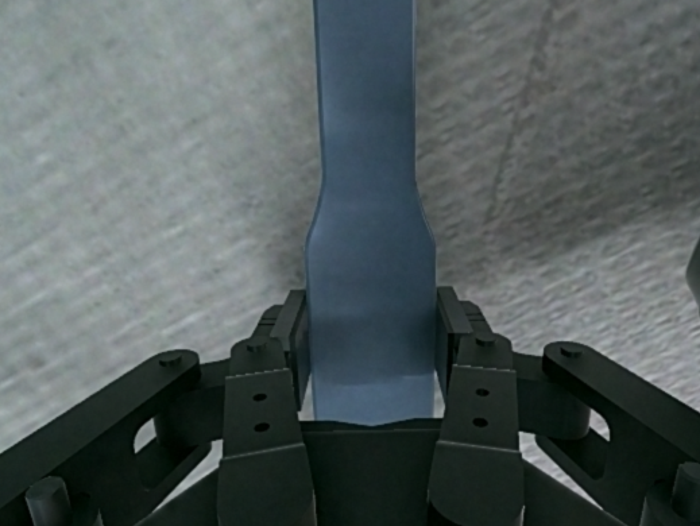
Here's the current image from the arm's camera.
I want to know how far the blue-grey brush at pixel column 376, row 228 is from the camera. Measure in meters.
0.137 m
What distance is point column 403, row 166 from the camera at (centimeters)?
13.0 cm
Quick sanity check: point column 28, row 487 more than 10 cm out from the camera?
No
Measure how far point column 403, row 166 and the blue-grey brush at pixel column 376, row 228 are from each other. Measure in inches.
0.7 in
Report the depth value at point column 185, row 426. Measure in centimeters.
11.3 cm
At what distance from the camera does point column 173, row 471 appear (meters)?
0.108 m
